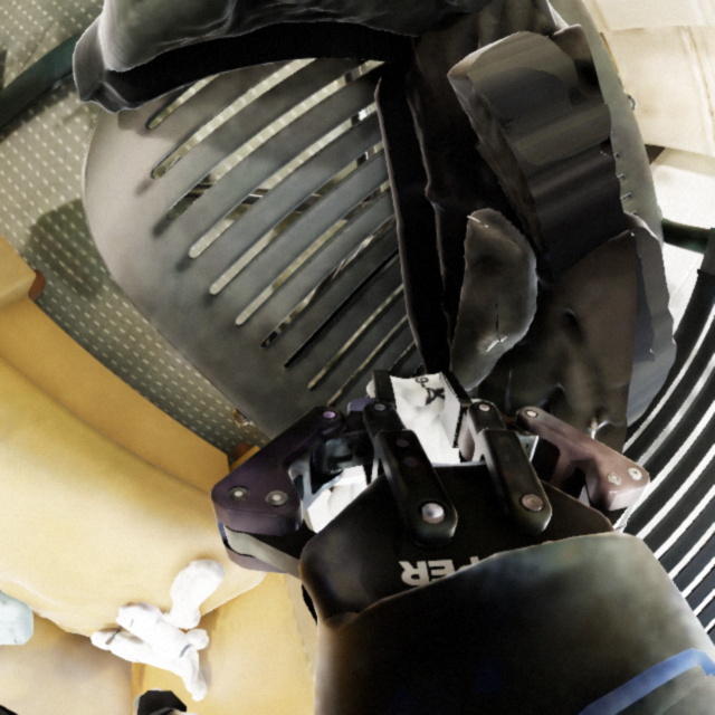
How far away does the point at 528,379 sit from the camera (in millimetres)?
189

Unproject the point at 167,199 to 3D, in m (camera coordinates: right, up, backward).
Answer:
(-0.104, 0.086, -0.160)

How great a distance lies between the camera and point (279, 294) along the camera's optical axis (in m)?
0.219

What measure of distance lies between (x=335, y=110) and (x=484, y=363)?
179 mm

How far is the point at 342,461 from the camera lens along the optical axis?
12.3 centimetres

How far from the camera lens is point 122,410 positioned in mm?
505

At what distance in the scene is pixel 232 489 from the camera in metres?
0.082

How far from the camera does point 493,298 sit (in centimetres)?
16.4

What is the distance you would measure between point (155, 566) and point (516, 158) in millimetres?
544

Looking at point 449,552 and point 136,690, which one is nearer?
point 449,552

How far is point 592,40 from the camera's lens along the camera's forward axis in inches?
6.55

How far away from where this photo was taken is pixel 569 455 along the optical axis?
10.5cm

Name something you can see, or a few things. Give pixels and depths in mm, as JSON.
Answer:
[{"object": "black office chair", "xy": [130, 221], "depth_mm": 155}, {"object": "long white sock", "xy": [205, 578], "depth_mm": 359}]

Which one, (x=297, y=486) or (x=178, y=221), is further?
(x=178, y=221)

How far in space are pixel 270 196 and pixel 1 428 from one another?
37.9 cm

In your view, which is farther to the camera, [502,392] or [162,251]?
[502,392]

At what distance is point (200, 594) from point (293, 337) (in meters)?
0.397

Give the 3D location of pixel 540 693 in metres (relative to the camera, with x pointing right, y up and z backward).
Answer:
(0.019, -0.036, -0.022)
